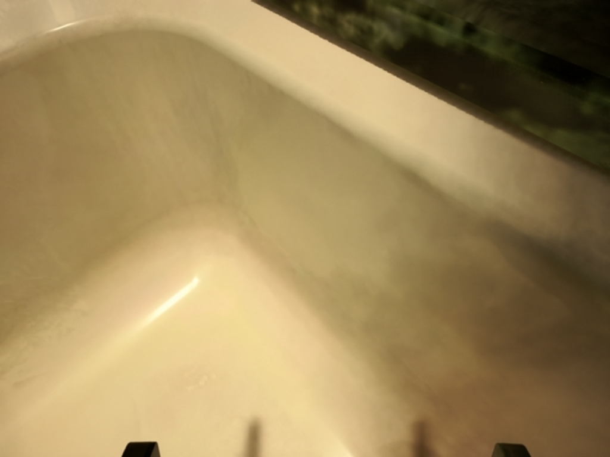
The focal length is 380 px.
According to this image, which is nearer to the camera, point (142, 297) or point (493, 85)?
point (493, 85)

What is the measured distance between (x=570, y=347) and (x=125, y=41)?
224 millimetres

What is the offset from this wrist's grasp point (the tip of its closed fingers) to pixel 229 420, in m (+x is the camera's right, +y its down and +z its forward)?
(-0.054, 0.067, 0.136)

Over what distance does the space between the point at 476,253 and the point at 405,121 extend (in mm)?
48

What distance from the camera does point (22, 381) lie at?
25.8 centimetres

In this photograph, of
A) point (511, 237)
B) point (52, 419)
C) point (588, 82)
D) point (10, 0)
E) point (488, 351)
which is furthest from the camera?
point (52, 419)

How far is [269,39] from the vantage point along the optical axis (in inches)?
5.97

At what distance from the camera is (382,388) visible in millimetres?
232

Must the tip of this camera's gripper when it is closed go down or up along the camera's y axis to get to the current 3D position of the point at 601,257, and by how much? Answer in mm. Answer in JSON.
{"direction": "up", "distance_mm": 51}

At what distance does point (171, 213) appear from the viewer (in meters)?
0.282

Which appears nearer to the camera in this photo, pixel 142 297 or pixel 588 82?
pixel 588 82

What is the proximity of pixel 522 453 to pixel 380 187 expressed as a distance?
8.8 cm

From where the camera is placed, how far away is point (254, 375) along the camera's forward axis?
0.857 feet

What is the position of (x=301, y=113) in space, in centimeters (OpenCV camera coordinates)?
(-0.1, -4.5, 14.9)

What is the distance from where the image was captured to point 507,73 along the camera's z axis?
0.096m

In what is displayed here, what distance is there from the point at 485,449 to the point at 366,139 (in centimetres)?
17.2

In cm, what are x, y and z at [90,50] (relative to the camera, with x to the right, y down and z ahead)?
(-10.6, -8.8, 18.8)

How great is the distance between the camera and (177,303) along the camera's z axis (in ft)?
0.956

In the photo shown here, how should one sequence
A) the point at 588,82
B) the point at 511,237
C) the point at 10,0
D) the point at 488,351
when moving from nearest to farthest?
the point at 588,82 < the point at 511,237 < the point at 488,351 < the point at 10,0

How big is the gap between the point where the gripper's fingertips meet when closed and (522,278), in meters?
0.074

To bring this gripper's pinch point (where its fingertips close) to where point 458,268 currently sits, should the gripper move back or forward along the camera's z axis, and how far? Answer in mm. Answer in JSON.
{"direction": "forward", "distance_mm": 20}

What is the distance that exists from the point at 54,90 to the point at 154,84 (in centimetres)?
4.7

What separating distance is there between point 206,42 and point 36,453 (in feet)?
0.895

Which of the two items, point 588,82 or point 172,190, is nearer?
point 588,82

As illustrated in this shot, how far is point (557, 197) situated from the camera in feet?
0.329

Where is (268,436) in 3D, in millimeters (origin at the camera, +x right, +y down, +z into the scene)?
(-23, 132, 242)

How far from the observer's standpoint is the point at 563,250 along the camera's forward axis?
100 mm
